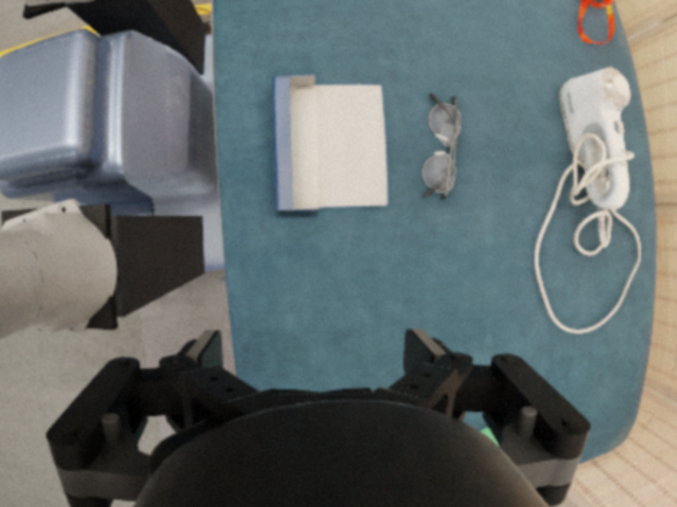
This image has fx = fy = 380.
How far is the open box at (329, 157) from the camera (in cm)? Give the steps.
True size ≈ 15.5 cm
Edge pixels: (327, 85), (332, 207)
Size in pixels = √((332 − 327)² + (207 − 85)²) = 122 px
Depth = focal length × true size ÷ size in pixels = 380 × 15.5 ÷ 122 = 48.3 cm
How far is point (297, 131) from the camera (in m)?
0.462
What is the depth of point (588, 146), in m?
0.419
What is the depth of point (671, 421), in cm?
48.0
